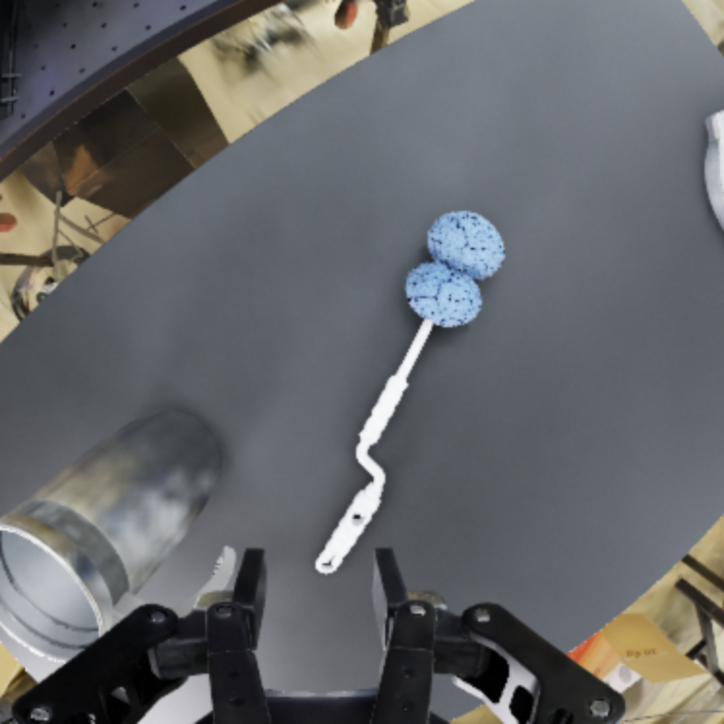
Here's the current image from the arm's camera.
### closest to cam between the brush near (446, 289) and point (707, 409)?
the brush near (446, 289)

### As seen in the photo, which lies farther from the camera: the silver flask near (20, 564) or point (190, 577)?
point (190, 577)

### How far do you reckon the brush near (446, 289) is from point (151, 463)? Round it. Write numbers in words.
twenty-three centimetres

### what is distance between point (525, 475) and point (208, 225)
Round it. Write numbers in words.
thirty-seven centimetres

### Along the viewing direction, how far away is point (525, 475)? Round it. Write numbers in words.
forty centimetres

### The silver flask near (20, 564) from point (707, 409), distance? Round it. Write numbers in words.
sixty-four centimetres

